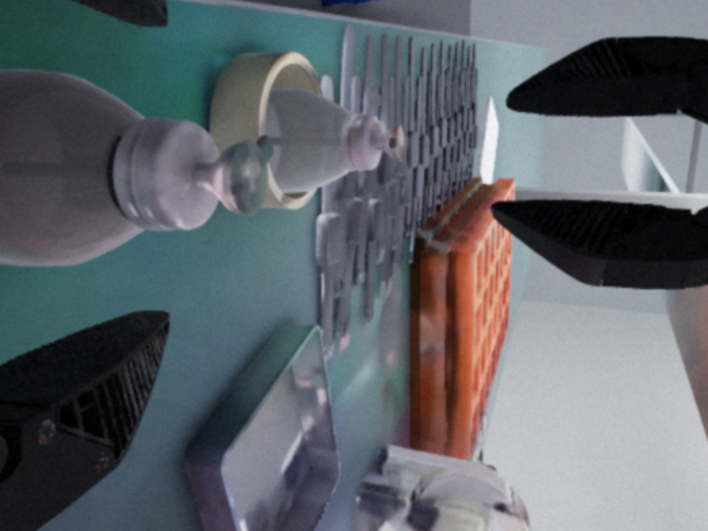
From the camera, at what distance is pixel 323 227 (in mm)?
484

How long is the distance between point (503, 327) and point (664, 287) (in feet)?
3.320

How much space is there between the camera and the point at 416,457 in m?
0.705

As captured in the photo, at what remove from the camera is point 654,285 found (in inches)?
9.51

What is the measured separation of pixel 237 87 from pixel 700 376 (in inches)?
47.17

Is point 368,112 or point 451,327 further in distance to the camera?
point 451,327

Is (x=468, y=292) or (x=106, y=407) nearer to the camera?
(x=106, y=407)

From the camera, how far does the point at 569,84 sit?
10.68 inches

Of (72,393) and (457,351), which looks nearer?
(72,393)

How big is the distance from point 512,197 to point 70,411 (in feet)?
3.786

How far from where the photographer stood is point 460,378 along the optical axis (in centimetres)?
83.0

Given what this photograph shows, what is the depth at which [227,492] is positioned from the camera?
336 mm

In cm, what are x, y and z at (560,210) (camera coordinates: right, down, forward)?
(8.6, -2.3, 24.5)

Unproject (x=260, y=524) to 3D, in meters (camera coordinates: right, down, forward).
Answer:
(-0.068, 0.188, 0.435)

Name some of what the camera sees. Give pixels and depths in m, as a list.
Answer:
- metal tray (274,406): 0.441 m

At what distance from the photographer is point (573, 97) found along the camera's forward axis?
27.8 centimetres

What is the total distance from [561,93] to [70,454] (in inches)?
9.85

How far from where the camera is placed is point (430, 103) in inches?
32.03
